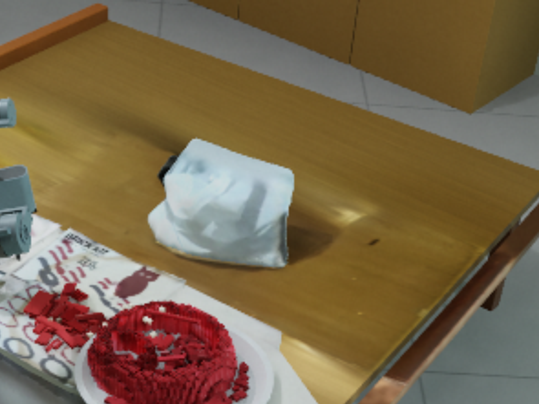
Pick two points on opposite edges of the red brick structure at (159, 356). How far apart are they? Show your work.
Real size ~ 26.8 cm
Opposite edges: (87, 356), (235, 356)
Size in the image = 235 - 87 = 148 px
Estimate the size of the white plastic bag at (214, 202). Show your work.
Real size ~ 33.9 cm
Opposite edges: (164, 186), (286, 227)
Size in the image = sqrt((286 - 164)**2 + (227 - 186)**2) = 129 px
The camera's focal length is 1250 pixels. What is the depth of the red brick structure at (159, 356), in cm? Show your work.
Distance from the camera = focal length * real size / size in the image = 1250 * 26.8 / 148 = 226.4 cm
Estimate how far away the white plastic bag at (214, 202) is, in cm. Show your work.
Distance from the camera = focal length * real size / size in the image = 1250 * 33.9 / 129 = 328.5 cm
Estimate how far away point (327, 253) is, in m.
3.275
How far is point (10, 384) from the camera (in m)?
2.323
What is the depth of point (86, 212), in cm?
332.0
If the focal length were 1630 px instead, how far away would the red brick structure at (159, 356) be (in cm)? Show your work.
Distance from the camera = focal length * real size / size in the image = 1630 * 26.8 / 148 = 295.2 cm
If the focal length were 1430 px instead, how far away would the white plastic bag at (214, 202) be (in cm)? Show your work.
Distance from the camera = focal length * real size / size in the image = 1430 * 33.9 / 129 = 375.8 cm
